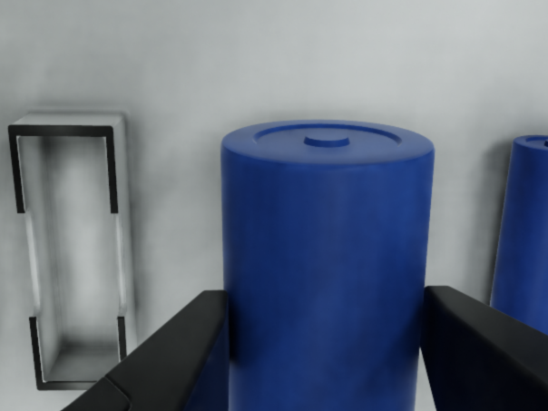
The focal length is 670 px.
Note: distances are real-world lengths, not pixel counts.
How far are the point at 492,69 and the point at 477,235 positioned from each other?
0.035 meters

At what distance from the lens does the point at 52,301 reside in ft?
0.461

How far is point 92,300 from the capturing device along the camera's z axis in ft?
0.473

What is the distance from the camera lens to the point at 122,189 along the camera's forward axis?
129 mm

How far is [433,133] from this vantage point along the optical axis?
5.35 inches

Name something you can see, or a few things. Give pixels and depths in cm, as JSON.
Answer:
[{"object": "thin blue cylinder", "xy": [543, 170], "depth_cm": 12.5}]

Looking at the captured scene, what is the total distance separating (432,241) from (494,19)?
0.047 metres

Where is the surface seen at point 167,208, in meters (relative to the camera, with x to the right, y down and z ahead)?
(-0.022, 0.001, 0.139)

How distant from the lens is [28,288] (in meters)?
0.143

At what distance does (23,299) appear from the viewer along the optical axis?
0.471ft

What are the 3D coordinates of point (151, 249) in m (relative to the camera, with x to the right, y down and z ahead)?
(-0.026, 0.009, 0.141)

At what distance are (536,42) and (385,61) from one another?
3.0cm

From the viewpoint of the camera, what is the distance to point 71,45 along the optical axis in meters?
0.128

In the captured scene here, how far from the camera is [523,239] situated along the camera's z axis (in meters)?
0.130

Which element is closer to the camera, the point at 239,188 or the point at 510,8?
the point at 239,188

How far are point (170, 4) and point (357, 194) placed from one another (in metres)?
0.060

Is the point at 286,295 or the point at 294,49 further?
the point at 294,49
